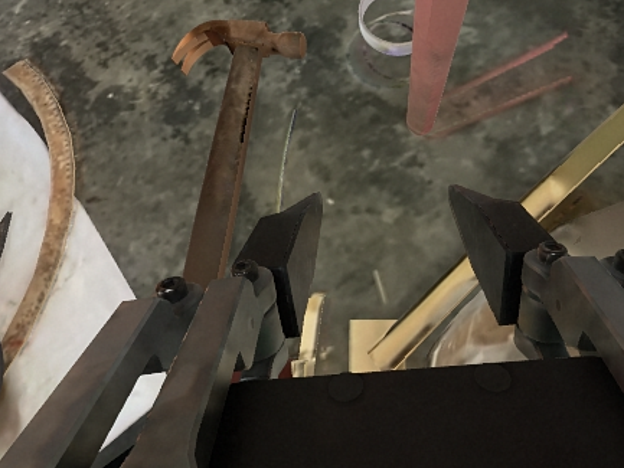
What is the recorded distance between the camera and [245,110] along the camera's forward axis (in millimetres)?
362

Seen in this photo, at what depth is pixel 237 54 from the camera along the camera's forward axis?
373 mm

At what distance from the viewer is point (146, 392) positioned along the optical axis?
0.356m

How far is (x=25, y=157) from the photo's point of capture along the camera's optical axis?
42.3cm

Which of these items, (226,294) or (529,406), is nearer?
(529,406)

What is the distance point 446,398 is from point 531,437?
1.0 cm

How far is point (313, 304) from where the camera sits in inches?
13.07

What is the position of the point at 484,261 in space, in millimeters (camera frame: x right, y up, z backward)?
(47, -6, -90)

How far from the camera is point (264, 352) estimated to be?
3.14 inches

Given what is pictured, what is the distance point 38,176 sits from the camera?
416 millimetres

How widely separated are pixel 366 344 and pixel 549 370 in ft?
0.930

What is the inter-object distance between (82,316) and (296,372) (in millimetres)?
205

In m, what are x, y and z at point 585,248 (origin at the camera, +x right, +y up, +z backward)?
(0.235, -0.011, -0.275)

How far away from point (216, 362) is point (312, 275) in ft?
0.205

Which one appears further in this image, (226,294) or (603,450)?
(226,294)

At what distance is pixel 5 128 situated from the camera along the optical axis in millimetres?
434
